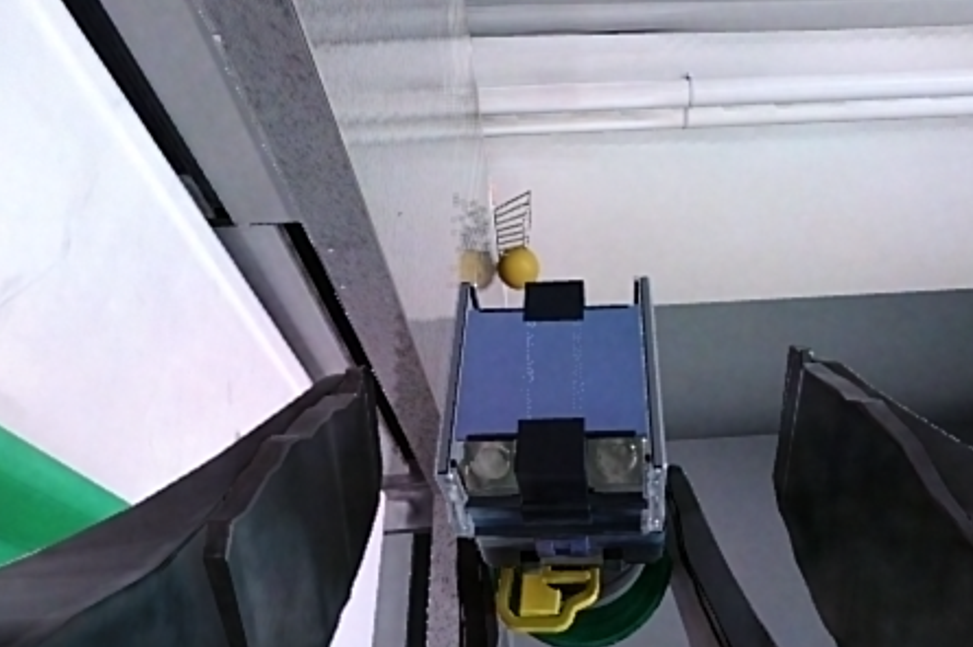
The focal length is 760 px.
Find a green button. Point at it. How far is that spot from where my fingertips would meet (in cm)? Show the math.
Where the fingertips would meet: at (575, 405), depth ≈ 12.2 cm
Green button: at (578, 545), depth ≈ 11.0 cm
Forward = object depth − fingertip depth = 11.0 − 12.2 = -1.2 cm
Right of the fingertips ≈ 0.1 cm
Down from the fingertips ≈ 1.8 cm
Straight-line distance = √(forward² + right² + down²) = √((-1.2)² + 0.1² + 1.8²) = 2.2 cm
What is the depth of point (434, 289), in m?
0.651
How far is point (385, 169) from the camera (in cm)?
48.7
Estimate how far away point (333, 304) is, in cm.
90.4
